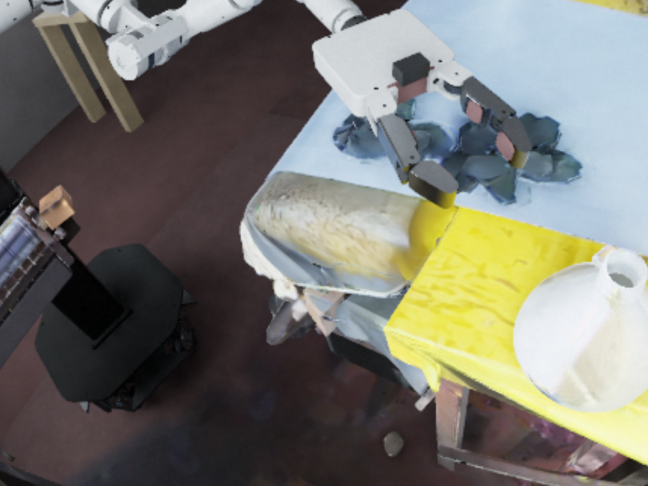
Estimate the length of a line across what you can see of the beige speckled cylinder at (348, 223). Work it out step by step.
Real span ~ 11.9 cm
Opposite edges: (339, 264), (357, 184)
Apparent span = sqrt((357 - 339)**2 + (264 - 184)**2) = 82 px
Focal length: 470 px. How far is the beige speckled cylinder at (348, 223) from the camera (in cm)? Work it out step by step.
Depth = focal length * real span / apparent span = 470 * 11.9 / 82 = 68.2 cm
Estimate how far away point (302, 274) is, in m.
0.749
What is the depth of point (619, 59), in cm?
77.0
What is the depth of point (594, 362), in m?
0.378
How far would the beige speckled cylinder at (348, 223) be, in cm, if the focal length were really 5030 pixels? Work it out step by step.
Depth = focal length * real span / apparent span = 5030 * 11.9 / 82 = 730.0 cm
